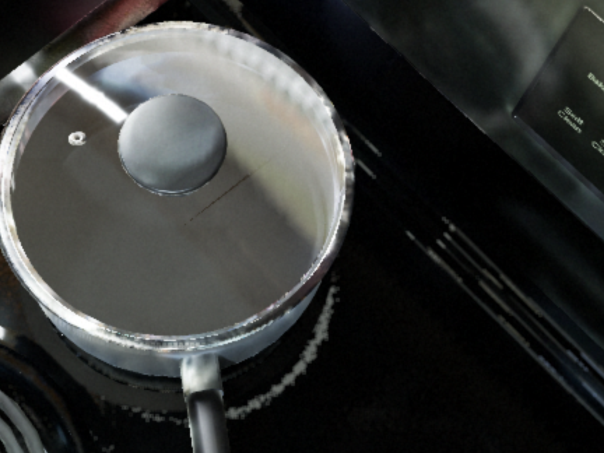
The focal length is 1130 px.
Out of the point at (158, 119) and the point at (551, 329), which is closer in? the point at (158, 119)
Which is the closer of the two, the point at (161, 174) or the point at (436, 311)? the point at (161, 174)
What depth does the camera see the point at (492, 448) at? approx. 71.7 centimeters
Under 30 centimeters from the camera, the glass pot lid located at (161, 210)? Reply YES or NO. NO
